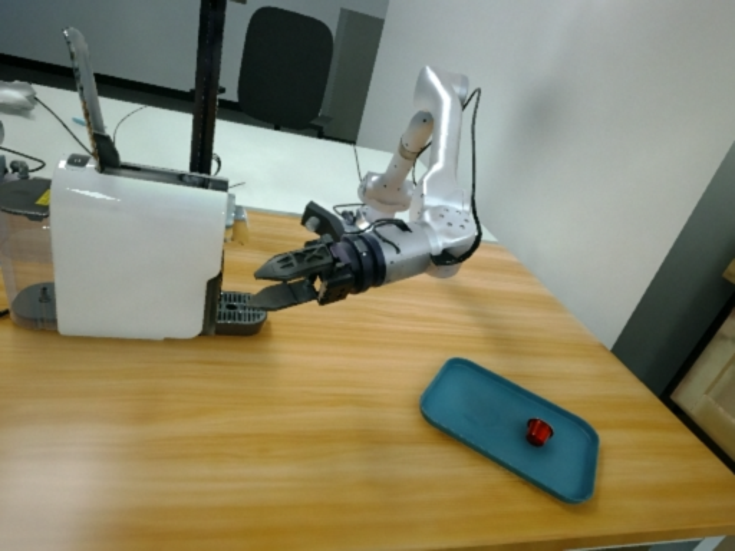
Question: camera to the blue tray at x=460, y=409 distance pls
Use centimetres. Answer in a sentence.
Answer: Measured from the camera, the blue tray at x=460, y=409 is 67.1 cm away.

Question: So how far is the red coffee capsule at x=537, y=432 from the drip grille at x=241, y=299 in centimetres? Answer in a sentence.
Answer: The direct distance between the red coffee capsule at x=537, y=432 and the drip grille at x=241, y=299 works out to 46.3 cm.

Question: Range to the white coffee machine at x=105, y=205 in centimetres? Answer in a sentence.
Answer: From where the picture was taken, the white coffee machine at x=105, y=205 is about 54.6 cm away.

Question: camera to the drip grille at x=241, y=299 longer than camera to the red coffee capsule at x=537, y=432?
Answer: Yes.

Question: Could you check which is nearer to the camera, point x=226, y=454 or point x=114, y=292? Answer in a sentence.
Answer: In this photo, of point x=226, y=454 and point x=114, y=292, the one closer to the camera is point x=226, y=454.

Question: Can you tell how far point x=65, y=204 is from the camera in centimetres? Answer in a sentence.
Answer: From the viewpoint of this photo, point x=65, y=204 is 53.4 cm away.

